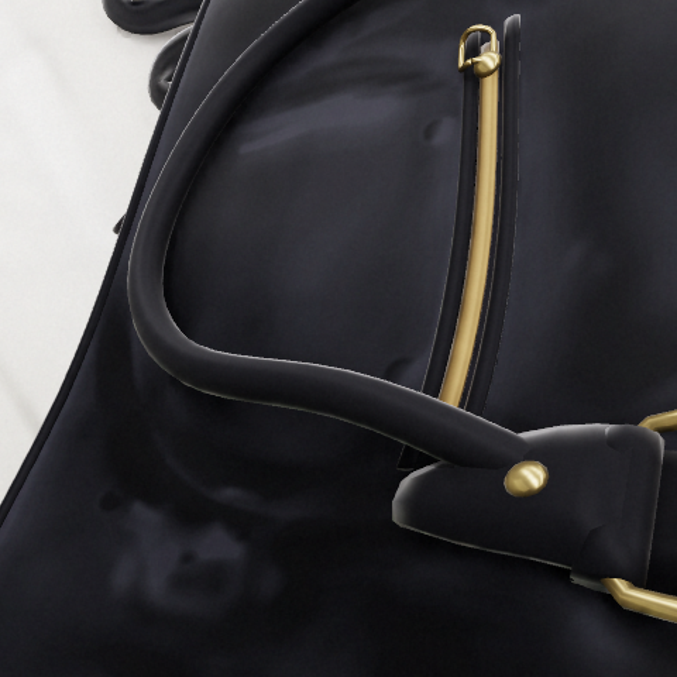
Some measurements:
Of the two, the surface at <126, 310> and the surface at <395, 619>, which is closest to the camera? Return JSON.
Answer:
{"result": "surface at <395, 619>"}
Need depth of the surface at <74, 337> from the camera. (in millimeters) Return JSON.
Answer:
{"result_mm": 360}
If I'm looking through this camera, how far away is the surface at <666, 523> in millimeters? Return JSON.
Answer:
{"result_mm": 111}
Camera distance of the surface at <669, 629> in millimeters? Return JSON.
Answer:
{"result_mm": 106}
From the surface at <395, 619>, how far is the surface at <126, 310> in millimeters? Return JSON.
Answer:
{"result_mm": 136}
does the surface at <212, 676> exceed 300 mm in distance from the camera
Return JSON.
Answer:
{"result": false}
